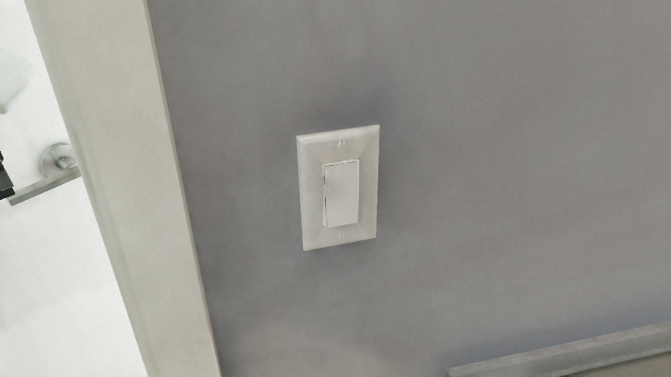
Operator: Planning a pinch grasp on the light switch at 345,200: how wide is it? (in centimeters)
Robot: 2.9 centimetres
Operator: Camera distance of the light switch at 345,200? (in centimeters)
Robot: 46.0 centimetres
